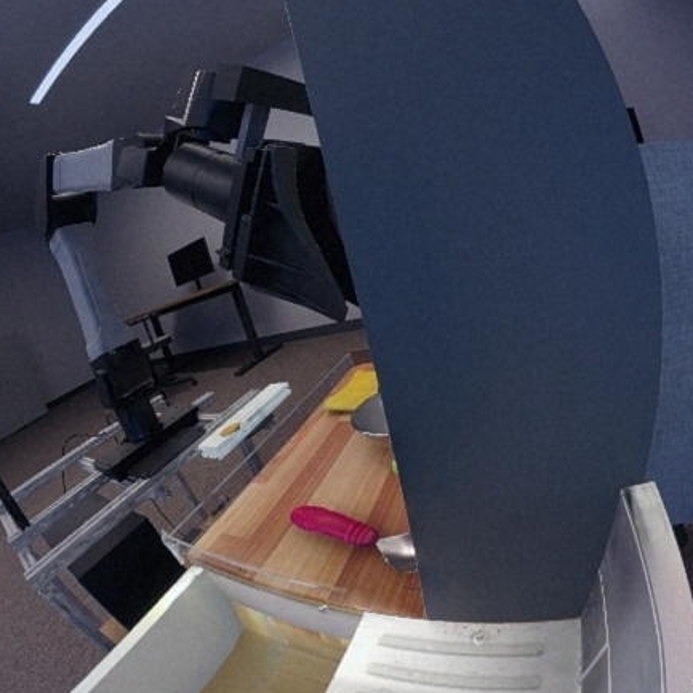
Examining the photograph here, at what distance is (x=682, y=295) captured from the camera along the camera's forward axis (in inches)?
13.88

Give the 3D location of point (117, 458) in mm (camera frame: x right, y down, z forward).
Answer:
(-323, 163, 404)

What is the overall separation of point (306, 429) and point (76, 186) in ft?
1.402

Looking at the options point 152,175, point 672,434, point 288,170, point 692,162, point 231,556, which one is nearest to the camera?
point 288,170

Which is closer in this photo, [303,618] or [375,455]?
[303,618]

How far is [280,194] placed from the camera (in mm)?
196

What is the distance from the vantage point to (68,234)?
14.20 inches

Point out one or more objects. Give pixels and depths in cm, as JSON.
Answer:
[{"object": "metal spoon", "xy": [309, 516], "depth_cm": 23.4}]

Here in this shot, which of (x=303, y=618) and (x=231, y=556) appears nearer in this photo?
(x=303, y=618)

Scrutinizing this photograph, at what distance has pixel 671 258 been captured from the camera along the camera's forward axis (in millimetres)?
346

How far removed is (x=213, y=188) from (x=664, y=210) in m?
0.582

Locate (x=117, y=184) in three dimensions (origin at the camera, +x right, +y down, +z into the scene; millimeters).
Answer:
(-231, -160, 271)

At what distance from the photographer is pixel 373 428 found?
346mm

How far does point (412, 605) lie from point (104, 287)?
1.679 ft

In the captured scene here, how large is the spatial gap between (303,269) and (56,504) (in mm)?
494

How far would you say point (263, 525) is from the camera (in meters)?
0.253

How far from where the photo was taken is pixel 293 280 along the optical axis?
23.6cm

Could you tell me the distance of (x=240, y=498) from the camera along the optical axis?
0.972 feet
